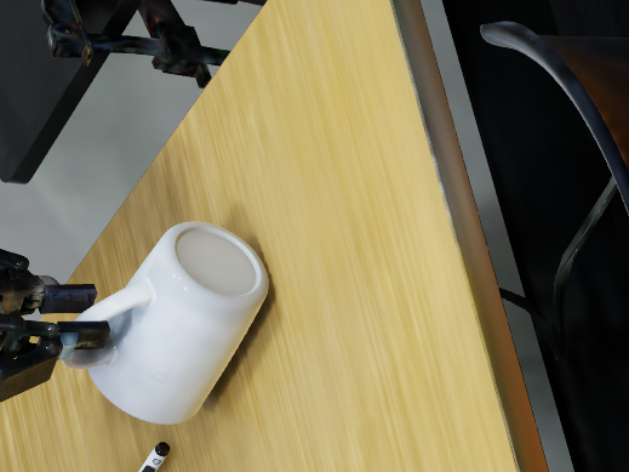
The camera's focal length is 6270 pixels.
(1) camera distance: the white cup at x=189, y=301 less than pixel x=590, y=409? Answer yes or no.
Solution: Yes.
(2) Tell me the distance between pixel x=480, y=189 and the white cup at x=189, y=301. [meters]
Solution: roughly 1.19m
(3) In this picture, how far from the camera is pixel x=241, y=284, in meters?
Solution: Somewhere near 4.29m.
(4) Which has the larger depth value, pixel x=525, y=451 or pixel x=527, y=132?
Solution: Pixel x=527, y=132 is further away.
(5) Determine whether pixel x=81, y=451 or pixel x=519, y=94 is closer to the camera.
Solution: Pixel x=81, y=451.
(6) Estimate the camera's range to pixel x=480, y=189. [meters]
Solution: About 5.43m from the camera.
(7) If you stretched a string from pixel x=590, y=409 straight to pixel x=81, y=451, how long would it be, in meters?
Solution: About 0.88m.
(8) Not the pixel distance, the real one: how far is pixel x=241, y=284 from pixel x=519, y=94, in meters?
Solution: Roughly 1.26m.
